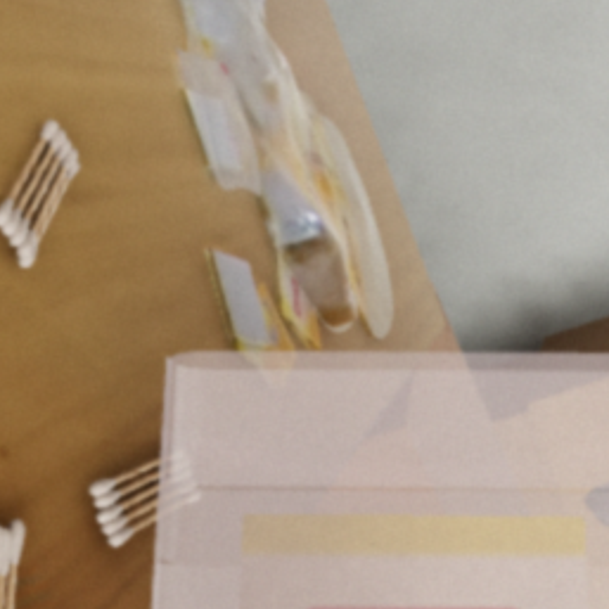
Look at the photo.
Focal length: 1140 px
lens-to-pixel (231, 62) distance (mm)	609
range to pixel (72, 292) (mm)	393
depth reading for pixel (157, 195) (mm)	487
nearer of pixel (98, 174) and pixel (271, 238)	pixel (98, 174)
